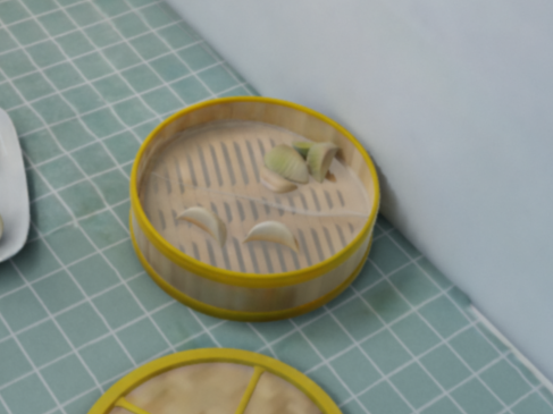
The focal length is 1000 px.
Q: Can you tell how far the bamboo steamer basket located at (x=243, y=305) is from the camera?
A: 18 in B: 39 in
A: B
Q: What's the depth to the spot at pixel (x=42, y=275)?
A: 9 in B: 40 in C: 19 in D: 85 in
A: B
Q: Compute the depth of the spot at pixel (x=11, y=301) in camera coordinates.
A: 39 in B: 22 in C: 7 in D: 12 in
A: A
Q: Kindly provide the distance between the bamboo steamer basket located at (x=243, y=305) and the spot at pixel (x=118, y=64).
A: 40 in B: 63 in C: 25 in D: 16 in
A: D
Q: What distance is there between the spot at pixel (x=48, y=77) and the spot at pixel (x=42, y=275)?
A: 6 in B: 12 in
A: B
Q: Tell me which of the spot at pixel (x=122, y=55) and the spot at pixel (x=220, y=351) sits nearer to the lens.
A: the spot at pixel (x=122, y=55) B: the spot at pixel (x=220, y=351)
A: B
